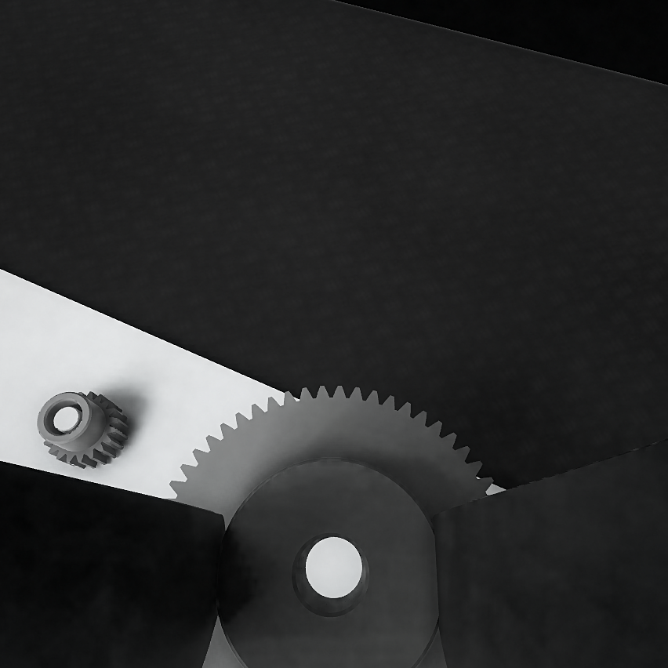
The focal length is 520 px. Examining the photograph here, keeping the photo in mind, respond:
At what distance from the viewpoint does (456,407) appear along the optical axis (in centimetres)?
18.0

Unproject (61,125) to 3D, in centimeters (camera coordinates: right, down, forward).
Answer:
(-12.2, -9.4, 23.9)

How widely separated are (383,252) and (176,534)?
163 millimetres

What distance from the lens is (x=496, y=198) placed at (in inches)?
8.56

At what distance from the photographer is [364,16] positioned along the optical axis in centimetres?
26.6

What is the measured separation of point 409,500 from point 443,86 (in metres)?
0.223

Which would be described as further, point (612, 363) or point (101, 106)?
point (101, 106)

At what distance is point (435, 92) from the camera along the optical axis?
0.244 metres

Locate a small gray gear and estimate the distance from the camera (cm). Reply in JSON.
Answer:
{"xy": [107, 422], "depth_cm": 16.3}

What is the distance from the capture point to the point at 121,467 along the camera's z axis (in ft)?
0.551

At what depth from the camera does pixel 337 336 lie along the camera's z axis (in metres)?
0.192

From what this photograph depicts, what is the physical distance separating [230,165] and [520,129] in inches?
5.12

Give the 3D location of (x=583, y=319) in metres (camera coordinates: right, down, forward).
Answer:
(0.094, -0.005, 0.193)

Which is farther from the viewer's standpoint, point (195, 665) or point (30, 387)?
point (30, 387)

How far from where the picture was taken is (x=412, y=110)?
0.786ft

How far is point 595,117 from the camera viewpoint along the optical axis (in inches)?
9.29

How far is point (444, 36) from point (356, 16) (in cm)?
4.6

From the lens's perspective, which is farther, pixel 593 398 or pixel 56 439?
pixel 593 398
